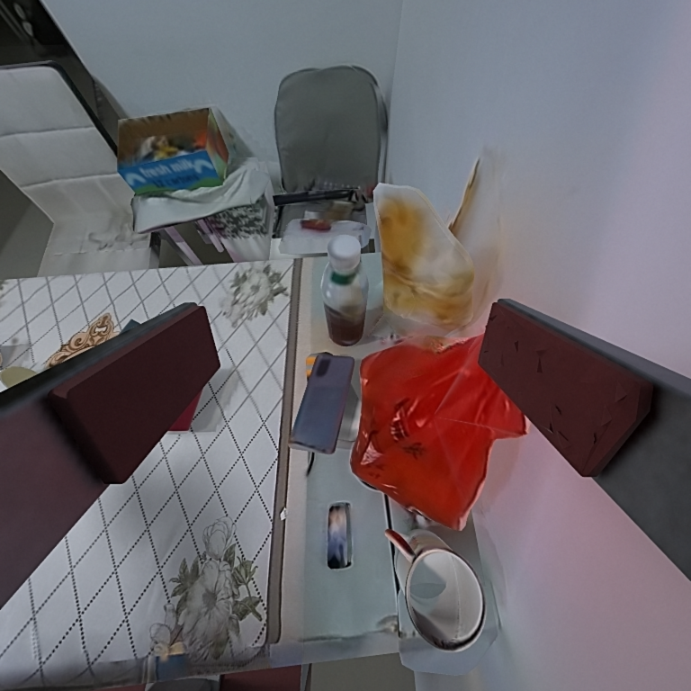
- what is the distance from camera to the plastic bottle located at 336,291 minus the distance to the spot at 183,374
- 11.5in
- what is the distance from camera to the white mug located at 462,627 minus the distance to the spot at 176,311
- 9.0in
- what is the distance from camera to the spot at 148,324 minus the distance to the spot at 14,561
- 1.0in
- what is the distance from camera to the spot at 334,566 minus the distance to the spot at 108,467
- 13.4in
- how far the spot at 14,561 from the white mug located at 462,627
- 17.3in
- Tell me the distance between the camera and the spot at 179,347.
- 2.5in
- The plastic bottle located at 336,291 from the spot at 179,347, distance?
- 12.0in
